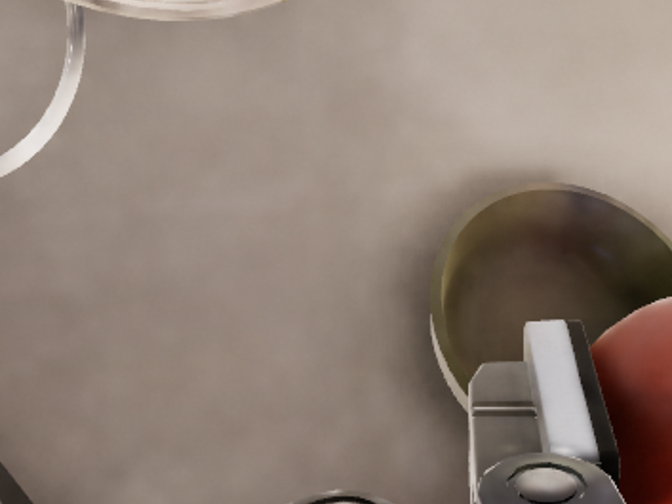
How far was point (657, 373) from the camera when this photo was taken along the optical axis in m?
0.143

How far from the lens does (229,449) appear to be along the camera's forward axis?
0.581ft

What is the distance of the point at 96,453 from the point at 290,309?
3.3 cm

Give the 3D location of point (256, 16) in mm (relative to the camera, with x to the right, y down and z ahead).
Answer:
(-12, -36, 209)

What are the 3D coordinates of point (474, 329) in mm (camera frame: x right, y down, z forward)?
(20, 11, 192)

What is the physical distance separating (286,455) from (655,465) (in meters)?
0.056

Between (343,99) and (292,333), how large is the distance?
40 mm

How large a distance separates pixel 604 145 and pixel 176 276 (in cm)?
7.3

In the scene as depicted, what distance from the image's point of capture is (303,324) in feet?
0.616

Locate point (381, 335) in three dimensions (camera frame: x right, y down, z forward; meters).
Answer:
(0.006, 0.012, 0.190)

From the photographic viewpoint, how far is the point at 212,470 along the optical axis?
175mm

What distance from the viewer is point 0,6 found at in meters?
0.199

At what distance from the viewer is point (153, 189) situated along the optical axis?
0.628ft

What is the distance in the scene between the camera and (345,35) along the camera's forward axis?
0.212 m

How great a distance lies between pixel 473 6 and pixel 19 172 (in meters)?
0.079

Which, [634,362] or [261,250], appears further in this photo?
[261,250]

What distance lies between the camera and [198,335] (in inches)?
7.21

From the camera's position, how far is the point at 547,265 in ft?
0.654

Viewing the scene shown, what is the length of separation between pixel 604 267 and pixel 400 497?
0.156 ft

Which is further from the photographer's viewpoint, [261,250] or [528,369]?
[261,250]
